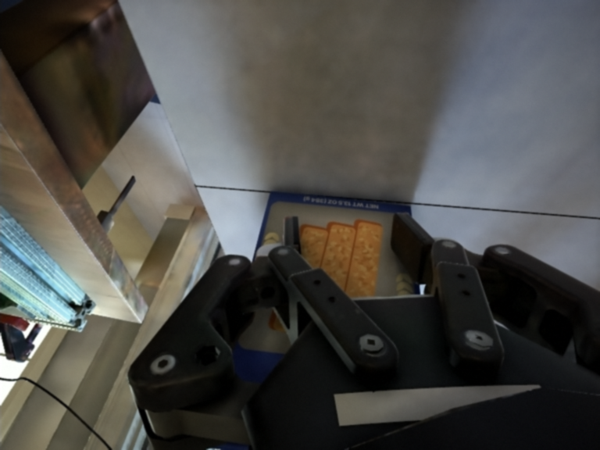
The distance from the camera to point (102, 401) is 37.9 inches.
In the real scene, point (495, 195) and point (426, 305) are separated by 4.7 inches, point to point.
Measured from the camera, the closer of point (220, 103) and point (395, 297) is point (395, 297).
Point (133, 72) sits 12.9 inches from the camera.
Going straight from point (133, 72) to point (102, 401) covers 41.1 inches.
